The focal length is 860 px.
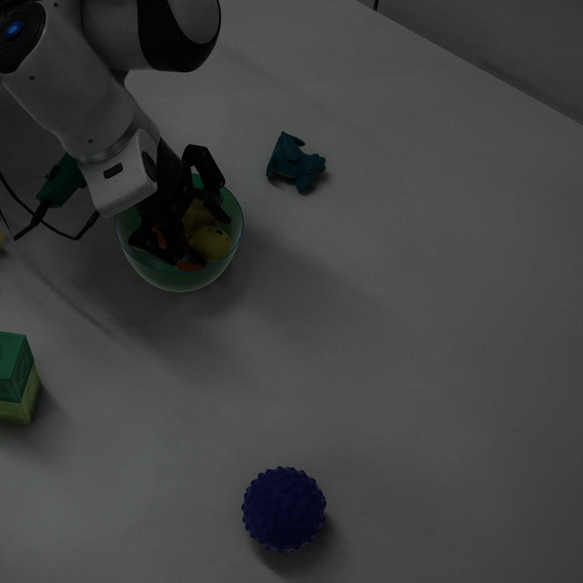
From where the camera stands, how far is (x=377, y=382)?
3.325 ft

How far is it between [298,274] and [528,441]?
342mm

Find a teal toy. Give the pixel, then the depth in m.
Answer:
[306, 172], 1.150 m

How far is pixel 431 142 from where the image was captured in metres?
1.240

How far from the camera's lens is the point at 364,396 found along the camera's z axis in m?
1.001

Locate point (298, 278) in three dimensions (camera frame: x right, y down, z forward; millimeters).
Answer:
(8, -17, 1087)

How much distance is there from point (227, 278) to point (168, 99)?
1.060 feet

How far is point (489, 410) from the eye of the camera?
3.300ft

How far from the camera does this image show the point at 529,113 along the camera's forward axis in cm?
129.2

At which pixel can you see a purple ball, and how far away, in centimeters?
(291, 498), 83.7 centimeters

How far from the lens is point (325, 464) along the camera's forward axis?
0.950 m

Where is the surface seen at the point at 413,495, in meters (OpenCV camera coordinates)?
(0.133, 0.222, 0.940)

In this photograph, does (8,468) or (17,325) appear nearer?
(8,468)

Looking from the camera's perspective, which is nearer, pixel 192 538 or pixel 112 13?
pixel 112 13

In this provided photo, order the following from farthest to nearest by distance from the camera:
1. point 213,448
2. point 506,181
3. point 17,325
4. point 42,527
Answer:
point 506,181, point 17,325, point 213,448, point 42,527

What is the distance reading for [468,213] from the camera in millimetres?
1171

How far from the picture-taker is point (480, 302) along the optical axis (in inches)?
42.96

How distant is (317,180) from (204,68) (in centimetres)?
26.6

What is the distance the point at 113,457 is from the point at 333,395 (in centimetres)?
25.8
